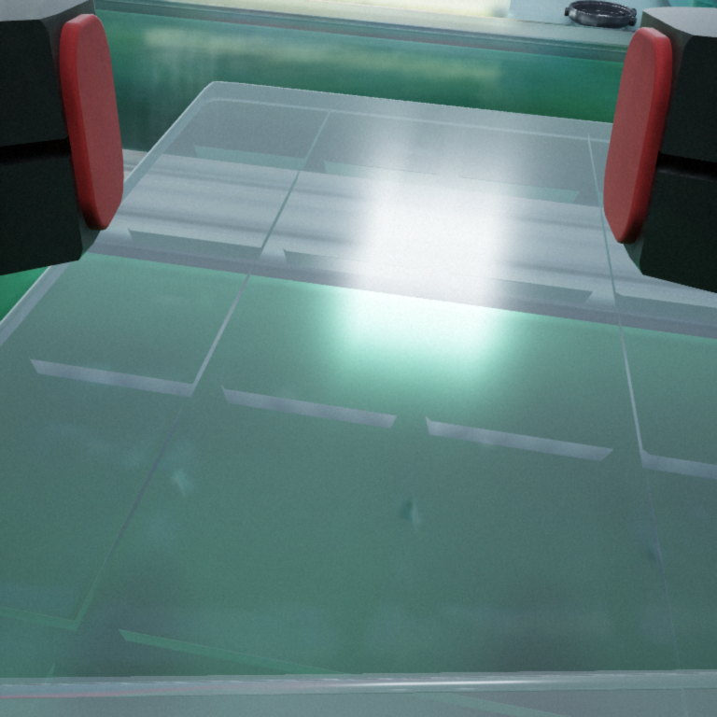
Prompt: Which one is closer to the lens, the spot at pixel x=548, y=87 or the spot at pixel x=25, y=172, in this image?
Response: spot at pixel x=25, y=172

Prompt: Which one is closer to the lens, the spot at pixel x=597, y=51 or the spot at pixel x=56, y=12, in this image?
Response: spot at pixel x=56, y=12

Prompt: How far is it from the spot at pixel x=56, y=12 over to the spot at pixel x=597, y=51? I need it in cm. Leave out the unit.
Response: 43.9

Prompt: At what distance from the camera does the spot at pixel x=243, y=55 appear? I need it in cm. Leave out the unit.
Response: 46.8

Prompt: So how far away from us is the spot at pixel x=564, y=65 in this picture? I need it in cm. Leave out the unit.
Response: 48.3

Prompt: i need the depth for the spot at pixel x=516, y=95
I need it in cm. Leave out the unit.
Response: 43.5

